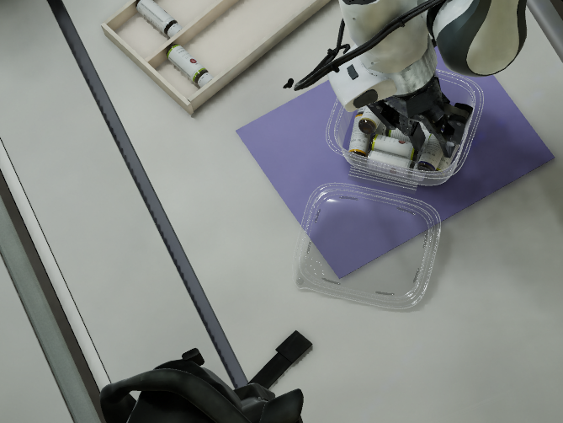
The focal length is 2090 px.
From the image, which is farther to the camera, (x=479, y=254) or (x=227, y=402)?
(x=479, y=254)

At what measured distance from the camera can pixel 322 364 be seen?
257.6cm

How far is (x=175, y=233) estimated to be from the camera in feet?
8.81

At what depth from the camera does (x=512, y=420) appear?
252.0 cm

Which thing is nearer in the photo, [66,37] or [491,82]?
[491,82]

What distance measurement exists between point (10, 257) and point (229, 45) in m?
0.68

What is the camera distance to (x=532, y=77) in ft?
8.99

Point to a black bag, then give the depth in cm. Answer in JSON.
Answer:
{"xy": [246, 418], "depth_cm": 218.3}

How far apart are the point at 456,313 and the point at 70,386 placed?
2.042 ft

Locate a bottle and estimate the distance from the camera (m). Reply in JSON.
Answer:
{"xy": [153, 15], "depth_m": 2.808}

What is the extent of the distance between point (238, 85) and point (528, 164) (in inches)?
15.75

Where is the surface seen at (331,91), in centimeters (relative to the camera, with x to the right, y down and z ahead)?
(6.7, -15.8, 275.5)

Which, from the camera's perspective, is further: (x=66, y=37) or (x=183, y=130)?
(x=66, y=37)

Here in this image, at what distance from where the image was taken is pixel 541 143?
269.1 cm

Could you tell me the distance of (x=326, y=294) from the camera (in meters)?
2.62

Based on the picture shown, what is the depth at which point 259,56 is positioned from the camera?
2786 millimetres

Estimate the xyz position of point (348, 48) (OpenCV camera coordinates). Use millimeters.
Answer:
(82, -199, 2557)

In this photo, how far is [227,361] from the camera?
2.71m

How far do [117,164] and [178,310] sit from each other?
0.23 m
